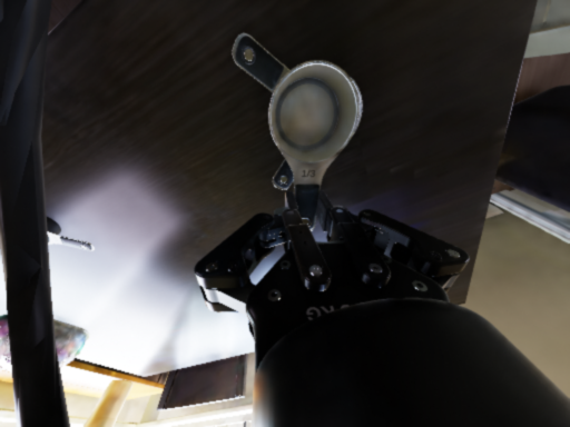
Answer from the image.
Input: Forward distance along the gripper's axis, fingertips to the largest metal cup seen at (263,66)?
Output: 7.0cm
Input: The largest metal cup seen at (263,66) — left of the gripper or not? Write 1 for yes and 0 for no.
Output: 1
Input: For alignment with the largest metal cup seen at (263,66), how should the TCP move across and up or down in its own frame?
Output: 3.5cm left, 11.2cm up
